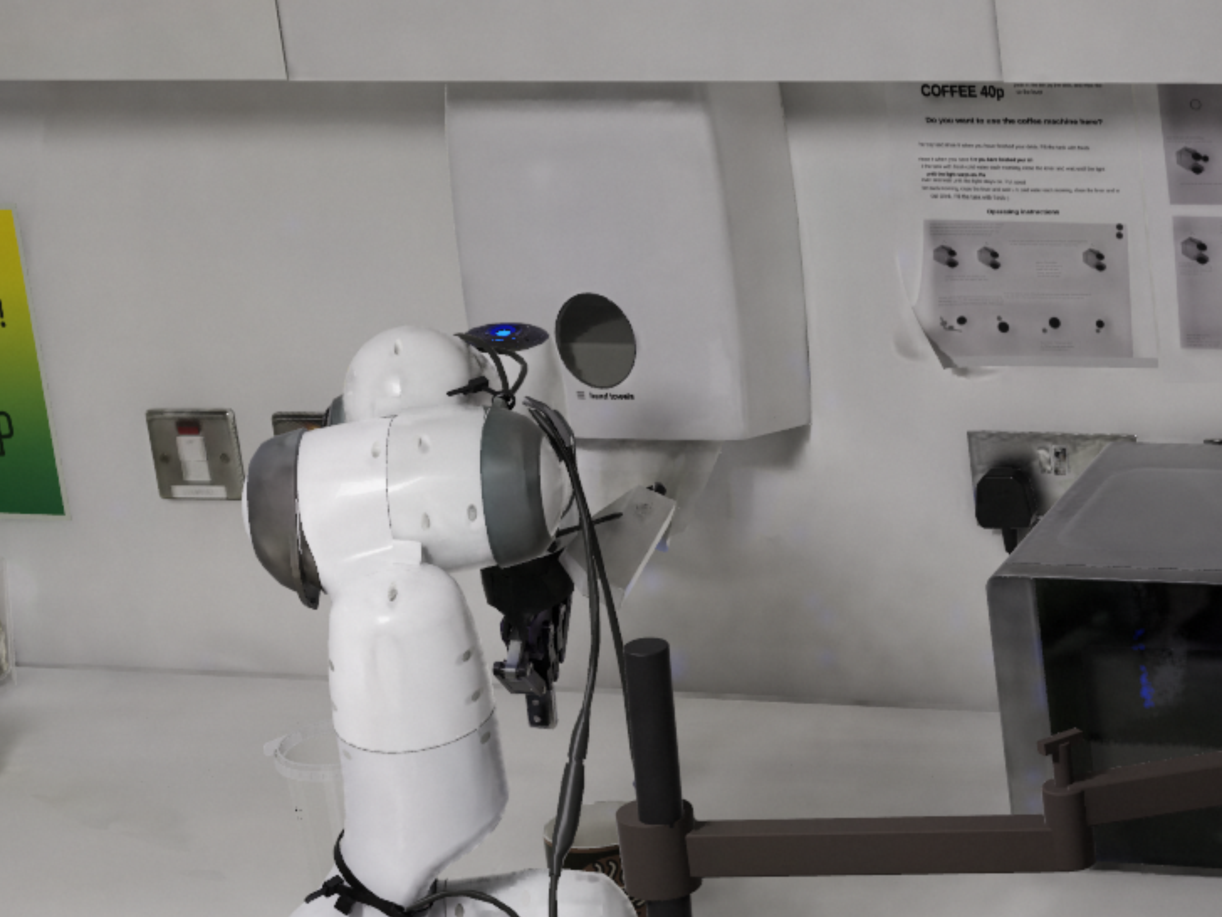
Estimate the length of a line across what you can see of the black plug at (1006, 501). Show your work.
Physical span ~ 7.3 cm
Edge pixels: (1006, 468), (1006, 552)
Apparent span = 552 - 468 = 84 px
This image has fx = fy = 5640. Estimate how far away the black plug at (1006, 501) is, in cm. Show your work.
Depth = focal length * physical span / apparent span = 5640 * 7.3 / 84 = 490.1 cm
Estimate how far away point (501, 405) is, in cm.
382.5
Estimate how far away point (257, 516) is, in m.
3.794
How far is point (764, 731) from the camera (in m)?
4.735
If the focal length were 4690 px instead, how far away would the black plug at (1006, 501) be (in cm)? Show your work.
Depth = focal length * physical span / apparent span = 4690 * 7.3 / 84 = 407.6 cm
